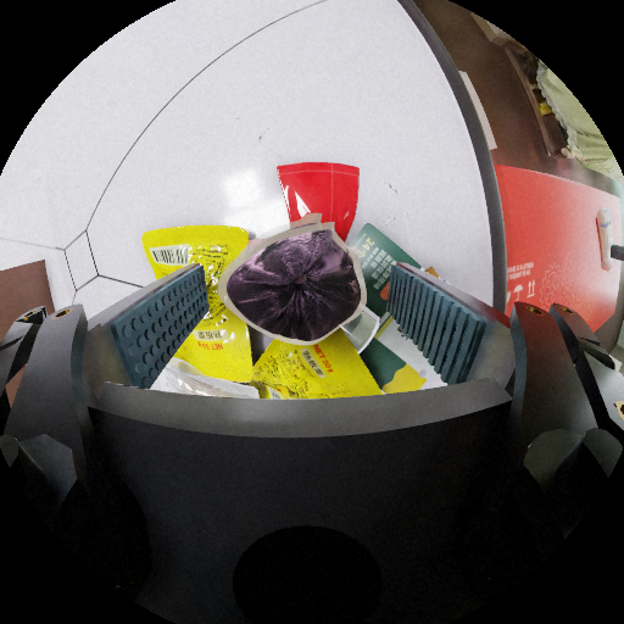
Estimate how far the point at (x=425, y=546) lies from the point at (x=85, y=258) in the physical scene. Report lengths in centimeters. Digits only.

25.8

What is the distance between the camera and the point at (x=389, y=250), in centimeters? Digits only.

14.8

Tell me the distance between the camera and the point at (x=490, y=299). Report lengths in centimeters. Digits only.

17.3

